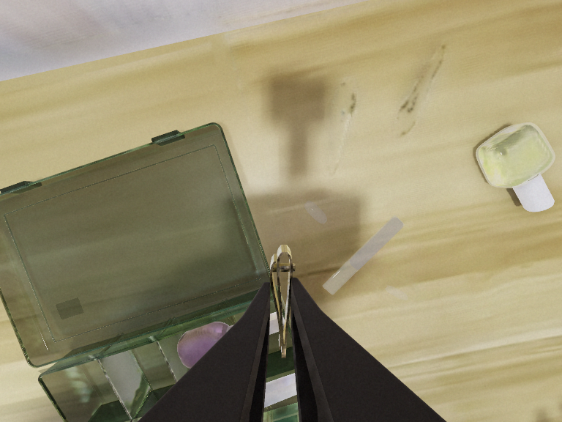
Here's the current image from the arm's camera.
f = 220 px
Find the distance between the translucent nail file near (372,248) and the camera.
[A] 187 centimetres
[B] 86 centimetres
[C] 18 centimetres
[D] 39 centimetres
C
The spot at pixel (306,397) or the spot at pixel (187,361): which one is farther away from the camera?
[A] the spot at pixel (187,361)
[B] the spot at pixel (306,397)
A
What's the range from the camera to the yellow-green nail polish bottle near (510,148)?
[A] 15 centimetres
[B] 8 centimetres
A
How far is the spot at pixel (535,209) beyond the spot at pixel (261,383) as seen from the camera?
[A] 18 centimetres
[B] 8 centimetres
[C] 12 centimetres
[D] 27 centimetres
B
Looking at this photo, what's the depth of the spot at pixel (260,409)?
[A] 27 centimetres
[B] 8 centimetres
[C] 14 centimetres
B
